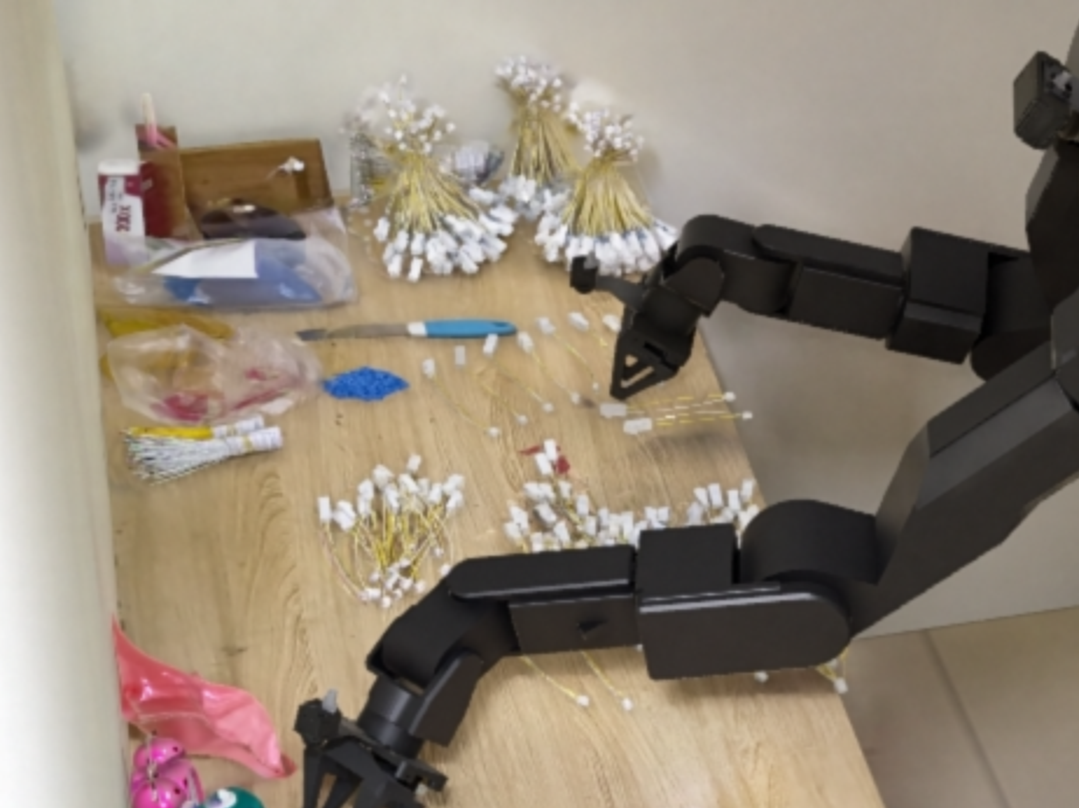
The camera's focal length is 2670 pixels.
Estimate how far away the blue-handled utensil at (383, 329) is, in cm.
277.0
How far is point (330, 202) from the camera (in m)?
2.96
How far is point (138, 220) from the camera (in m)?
2.84
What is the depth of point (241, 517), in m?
2.51
